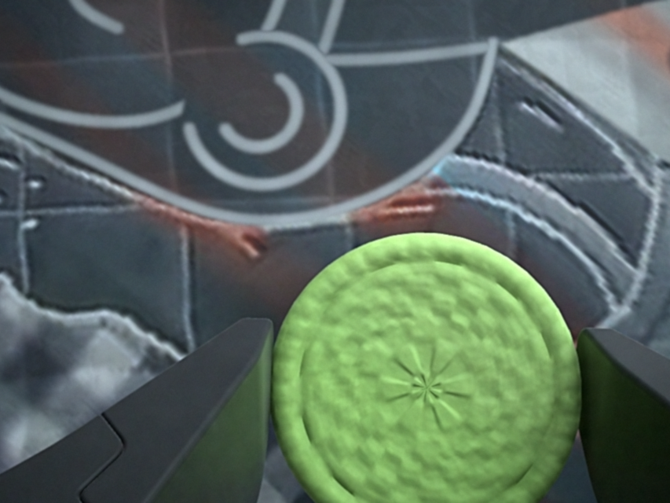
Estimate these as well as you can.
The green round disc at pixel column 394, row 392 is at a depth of 10.4 cm.
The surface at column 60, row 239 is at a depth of 16.4 cm.
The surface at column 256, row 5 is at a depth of 17.1 cm.
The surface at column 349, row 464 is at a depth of 10.3 cm.
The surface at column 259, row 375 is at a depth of 9.3 cm.
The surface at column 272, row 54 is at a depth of 16.9 cm.
